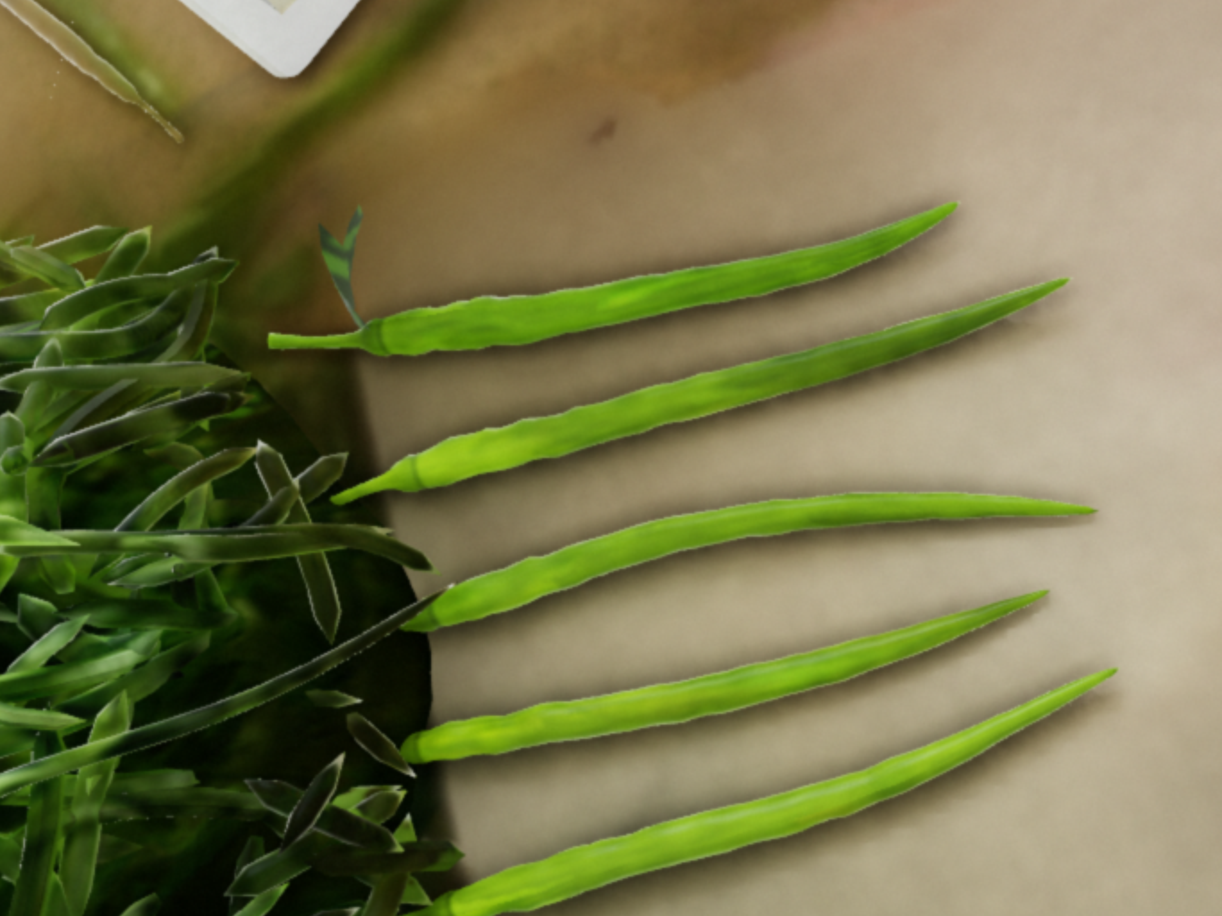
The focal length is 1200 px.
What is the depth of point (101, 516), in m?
0.465
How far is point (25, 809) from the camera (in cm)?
42.0
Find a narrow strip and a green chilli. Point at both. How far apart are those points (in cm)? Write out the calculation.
Narrow strip: at (27, 8), depth ≈ 59.0 cm
Green chilli: at (517, 330), depth ≈ 49.4 cm
Gap in the image plane ≈ 30.7 cm
Depth gap = 59.0 − 49.4 = 9.6 cm
Straight-line distance = √(gap in the image plane² + depth gap²) = √(30.7² + 9.6²) = 32.2 cm
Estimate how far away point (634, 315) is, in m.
0.486
